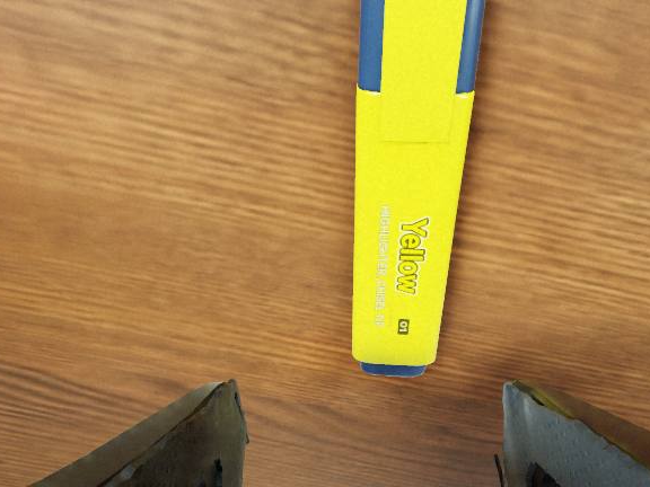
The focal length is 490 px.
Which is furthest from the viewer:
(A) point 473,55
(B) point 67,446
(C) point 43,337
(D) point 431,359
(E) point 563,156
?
(B) point 67,446

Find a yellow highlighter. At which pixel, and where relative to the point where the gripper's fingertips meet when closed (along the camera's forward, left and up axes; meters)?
(414, 187), offset (0.027, -0.012, 0.040)

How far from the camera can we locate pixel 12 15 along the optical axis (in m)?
0.108

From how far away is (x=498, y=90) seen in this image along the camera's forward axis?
10.7 cm

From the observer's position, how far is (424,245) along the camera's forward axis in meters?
0.113

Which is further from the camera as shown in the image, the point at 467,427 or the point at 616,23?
the point at 467,427

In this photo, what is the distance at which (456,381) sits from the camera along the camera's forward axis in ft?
0.509

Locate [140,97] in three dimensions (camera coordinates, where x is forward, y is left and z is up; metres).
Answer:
(0.115, 0.043, 0.034)

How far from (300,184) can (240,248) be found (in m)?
0.026

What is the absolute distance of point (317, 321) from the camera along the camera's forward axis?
5.77 inches

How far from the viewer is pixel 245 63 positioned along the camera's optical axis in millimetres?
109

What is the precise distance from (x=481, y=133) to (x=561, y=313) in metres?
0.061

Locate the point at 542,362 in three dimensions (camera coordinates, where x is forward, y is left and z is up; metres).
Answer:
(0.148, -0.067, -0.037)

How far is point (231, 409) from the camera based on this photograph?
7.5 centimetres

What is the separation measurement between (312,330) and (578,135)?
90 millimetres

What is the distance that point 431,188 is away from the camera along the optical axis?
106 millimetres

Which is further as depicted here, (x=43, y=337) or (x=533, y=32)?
(x=43, y=337)

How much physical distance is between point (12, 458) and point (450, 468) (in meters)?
0.168
